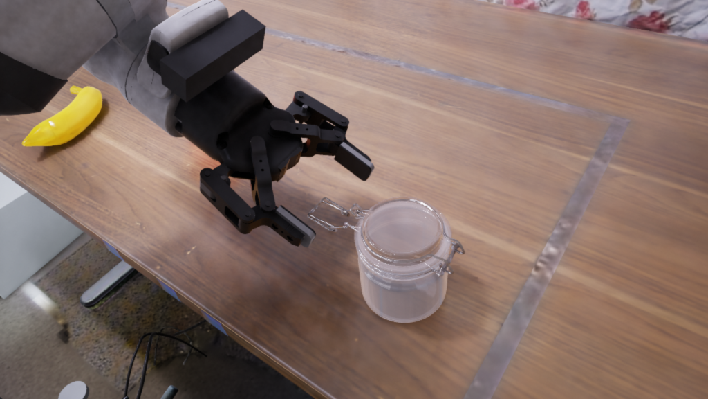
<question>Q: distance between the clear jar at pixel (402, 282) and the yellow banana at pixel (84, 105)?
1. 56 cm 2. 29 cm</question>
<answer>1</answer>
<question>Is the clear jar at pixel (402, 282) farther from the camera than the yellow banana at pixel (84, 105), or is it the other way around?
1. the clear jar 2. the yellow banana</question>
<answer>2</answer>
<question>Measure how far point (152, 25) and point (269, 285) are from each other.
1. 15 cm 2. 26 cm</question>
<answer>2</answer>
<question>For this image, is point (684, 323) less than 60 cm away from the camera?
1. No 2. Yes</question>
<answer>2</answer>
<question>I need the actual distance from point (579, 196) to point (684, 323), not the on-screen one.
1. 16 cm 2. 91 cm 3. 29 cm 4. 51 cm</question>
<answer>1</answer>
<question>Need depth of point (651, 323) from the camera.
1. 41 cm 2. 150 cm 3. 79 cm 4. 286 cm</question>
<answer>1</answer>
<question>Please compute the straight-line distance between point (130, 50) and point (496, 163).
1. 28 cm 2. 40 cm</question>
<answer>2</answer>
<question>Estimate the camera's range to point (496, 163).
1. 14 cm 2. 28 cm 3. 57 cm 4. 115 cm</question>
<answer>3</answer>
